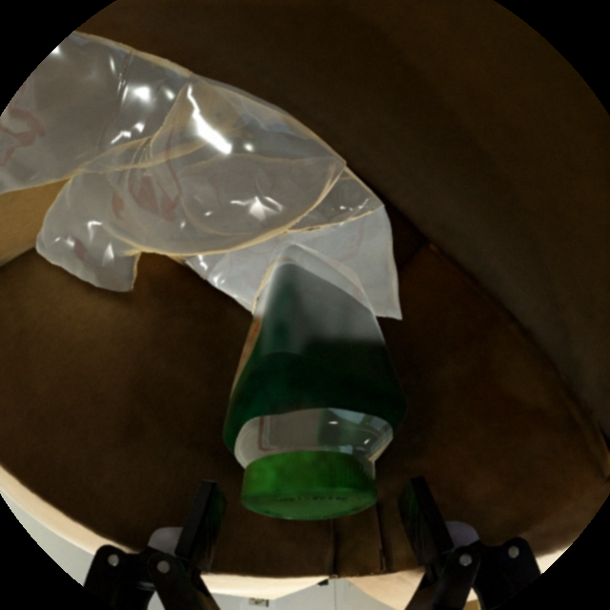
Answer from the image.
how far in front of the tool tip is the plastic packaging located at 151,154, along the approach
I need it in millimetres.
9
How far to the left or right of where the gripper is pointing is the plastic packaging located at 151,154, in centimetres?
left by 5.7
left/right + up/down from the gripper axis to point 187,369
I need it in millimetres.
left by 87 / up by 12
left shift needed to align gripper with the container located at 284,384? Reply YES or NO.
YES
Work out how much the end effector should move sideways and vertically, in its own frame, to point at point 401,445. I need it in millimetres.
right by 57 / down by 22
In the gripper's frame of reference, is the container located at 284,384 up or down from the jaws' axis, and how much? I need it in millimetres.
up by 48
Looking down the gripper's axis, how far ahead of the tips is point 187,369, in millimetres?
72
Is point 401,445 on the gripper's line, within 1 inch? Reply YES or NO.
NO
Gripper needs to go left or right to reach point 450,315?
right
